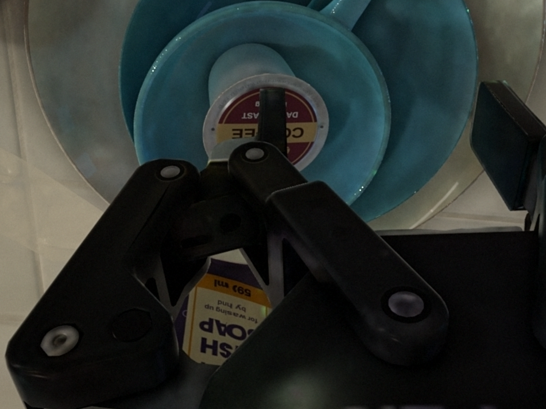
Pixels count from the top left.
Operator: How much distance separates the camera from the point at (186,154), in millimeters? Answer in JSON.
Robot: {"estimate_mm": 254}
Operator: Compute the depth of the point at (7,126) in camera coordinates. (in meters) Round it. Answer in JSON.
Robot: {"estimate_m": 0.28}
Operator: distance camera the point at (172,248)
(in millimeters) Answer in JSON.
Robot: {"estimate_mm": 125}
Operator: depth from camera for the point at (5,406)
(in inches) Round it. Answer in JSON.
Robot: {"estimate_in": 16}
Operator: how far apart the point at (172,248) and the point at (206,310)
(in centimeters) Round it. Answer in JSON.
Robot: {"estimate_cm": 16}
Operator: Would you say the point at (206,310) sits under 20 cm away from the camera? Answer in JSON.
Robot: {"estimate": false}
